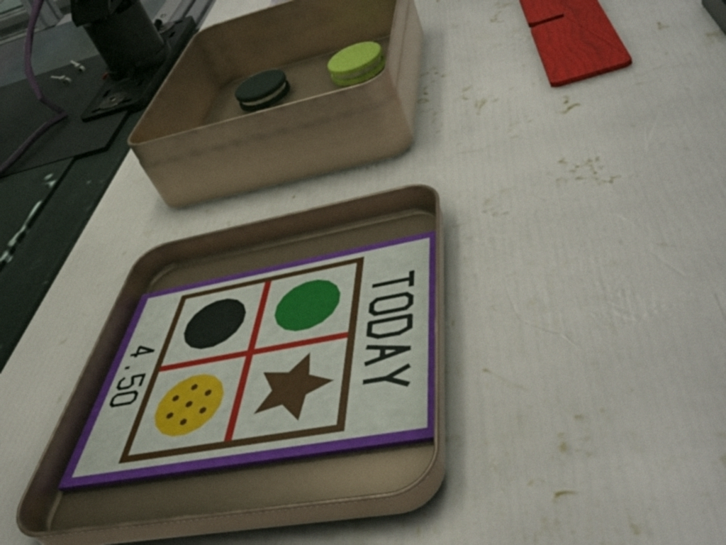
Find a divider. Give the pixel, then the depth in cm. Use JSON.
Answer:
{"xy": [571, 41], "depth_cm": 47.9}

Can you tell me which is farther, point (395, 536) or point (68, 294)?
point (68, 294)

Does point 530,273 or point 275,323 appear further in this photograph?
point 275,323

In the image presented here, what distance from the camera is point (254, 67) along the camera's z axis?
2.053 ft

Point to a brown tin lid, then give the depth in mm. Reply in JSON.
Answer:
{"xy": [237, 245], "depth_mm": 433}

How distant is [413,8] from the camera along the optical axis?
21.58 inches

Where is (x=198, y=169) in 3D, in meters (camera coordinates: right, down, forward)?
(-0.110, -0.069, 0.476)

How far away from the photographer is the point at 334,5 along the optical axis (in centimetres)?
58.0

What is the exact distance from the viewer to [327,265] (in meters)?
0.39

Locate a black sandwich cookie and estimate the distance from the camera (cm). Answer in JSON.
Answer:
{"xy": [266, 85], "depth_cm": 57.0}

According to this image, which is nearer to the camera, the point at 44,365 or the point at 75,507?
the point at 75,507

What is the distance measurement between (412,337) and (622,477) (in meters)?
0.11

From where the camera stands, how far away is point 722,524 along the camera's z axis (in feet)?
0.75

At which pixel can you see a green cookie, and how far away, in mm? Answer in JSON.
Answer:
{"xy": [364, 59], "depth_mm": 544}

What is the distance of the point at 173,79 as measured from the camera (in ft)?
1.82

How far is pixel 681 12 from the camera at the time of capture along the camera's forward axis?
468 millimetres

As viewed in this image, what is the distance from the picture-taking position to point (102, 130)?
65.4cm

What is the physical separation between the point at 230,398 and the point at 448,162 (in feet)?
0.63

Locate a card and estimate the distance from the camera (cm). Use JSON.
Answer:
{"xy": [215, 402], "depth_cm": 33.9}

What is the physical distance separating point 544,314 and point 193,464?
0.17 m

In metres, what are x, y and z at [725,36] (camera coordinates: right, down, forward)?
(0.218, -0.142, 0.430)

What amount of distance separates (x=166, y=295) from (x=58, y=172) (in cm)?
26.9
